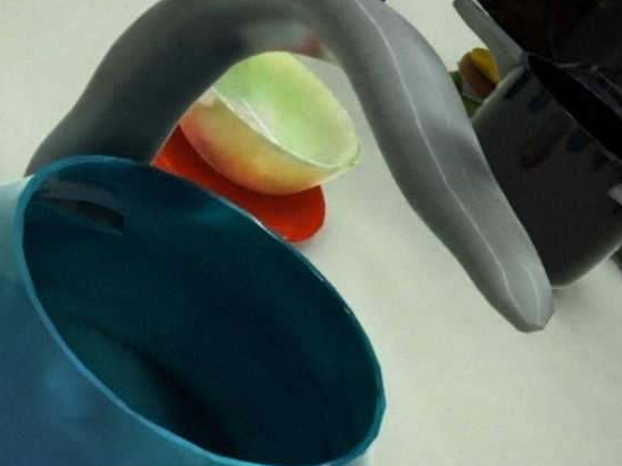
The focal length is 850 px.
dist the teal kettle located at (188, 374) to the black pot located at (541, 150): 0.253 meters.
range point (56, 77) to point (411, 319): 0.168 meters.
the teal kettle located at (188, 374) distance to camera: 0.234 meters.
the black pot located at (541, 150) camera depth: 0.422 meters.
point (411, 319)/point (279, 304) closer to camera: Point (279, 304).
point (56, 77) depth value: 0.310 meters.
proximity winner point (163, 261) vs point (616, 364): Point (163, 261).
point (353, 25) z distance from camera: 0.126 meters.
